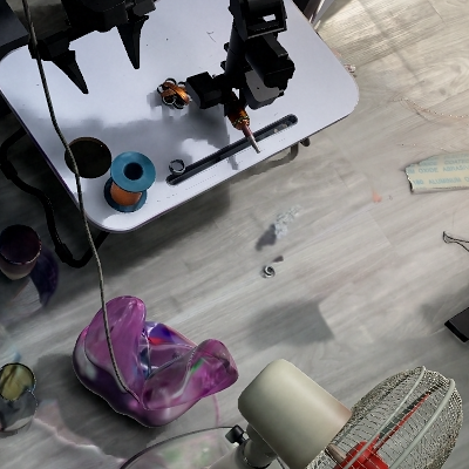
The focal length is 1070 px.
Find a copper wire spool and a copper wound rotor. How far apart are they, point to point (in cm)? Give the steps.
Copper wire spool: pixel (130, 175), depth ≈ 177.1 cm
Copper wound rotor: pixel (236, 109), depth ≈ 185.0 cm
Gap across the image ≈ 21.7 cm
Depth gap = 185.0 - 177.1 = 7.9 cm
Total distance = √(gap across the image² + depth gap²) = √(21.7² + 7.9²) = 23.1 cm
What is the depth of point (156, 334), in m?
1.877
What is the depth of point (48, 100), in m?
1.521
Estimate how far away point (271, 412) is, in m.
1.365
